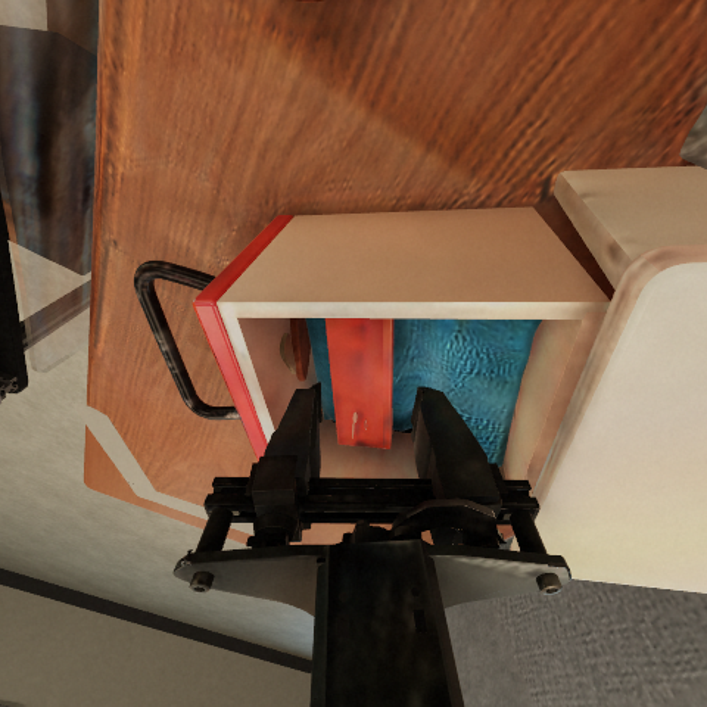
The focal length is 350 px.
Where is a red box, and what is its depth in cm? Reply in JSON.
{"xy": [371, 348], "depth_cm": 14.8}
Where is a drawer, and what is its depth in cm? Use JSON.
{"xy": [395, 274], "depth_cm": 11.6}
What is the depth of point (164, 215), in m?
0.186
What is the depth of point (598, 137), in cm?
14.2
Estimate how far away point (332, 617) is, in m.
0.074
